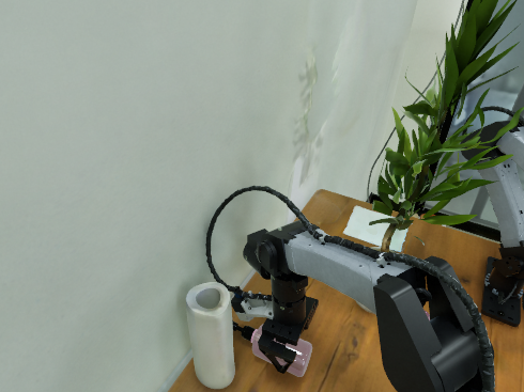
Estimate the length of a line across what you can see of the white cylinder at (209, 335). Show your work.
Physical span ≈ 7.3 cm
Edges: (190, 336), (233, 334)
Span in the image = √((233 − 190)² + (336 − 334)²) = 43 px
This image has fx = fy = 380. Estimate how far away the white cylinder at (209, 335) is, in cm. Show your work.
Distance from the camera = focal length × physical span / span in the image = 380 × 7.3 / 43 = 64.5 cm
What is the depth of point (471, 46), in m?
0.54
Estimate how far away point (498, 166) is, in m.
0.83
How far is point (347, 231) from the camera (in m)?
1.08
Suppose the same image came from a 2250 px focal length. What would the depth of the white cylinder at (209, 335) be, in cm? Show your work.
Distance from the camera = focal length × physical span / span in the image = 2250 × 7.3 / 43 = 382.0 cm
